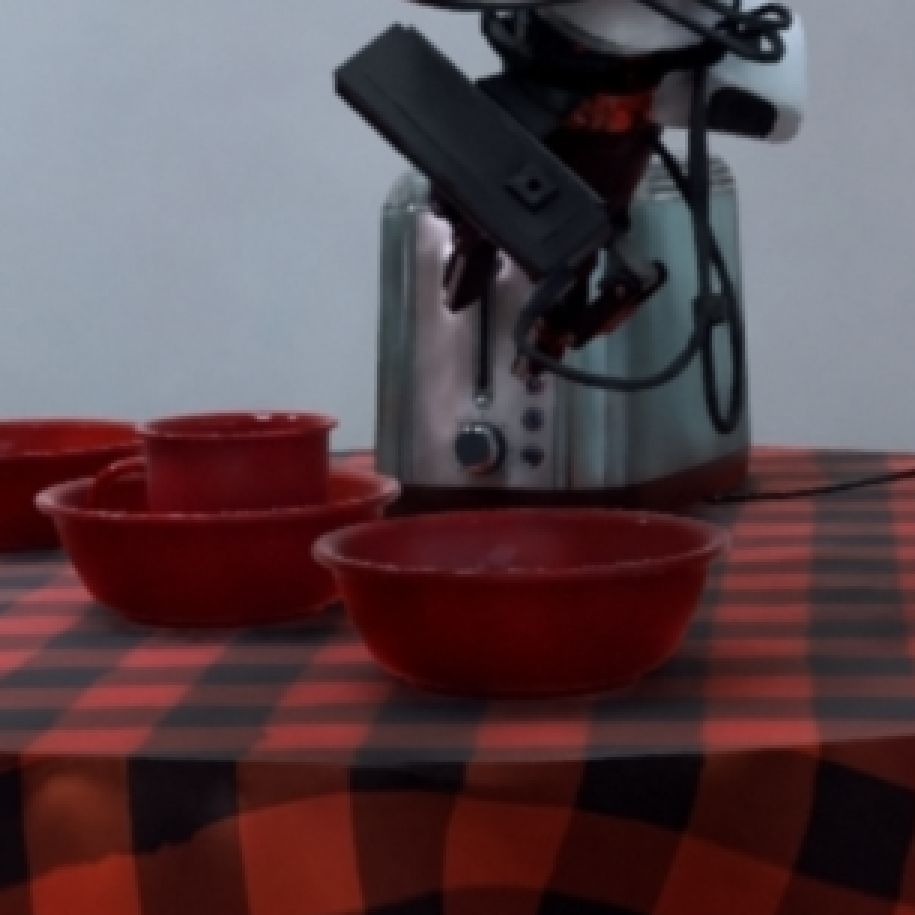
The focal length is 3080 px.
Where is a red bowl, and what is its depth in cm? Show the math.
Position in the image: (473, 641)
Edge pixels: (343, 604), (699, 604)
Size in pixels = 699 - 343 = 356 px
Actual size ~ 13.6 cm
Depth = focal length * actual size / size in pixels = 3080 * 13.6 / 356 = 117.7 cm
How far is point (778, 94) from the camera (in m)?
1.293
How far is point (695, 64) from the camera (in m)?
1.269
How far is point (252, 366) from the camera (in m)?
2.153
